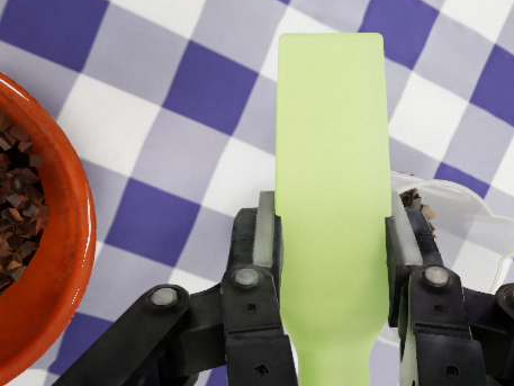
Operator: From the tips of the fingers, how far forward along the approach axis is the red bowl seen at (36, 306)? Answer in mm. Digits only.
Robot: 52
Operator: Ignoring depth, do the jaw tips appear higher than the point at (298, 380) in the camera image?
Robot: yes
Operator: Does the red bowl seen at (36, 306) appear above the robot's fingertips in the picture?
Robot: no
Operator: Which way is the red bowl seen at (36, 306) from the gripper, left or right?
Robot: left
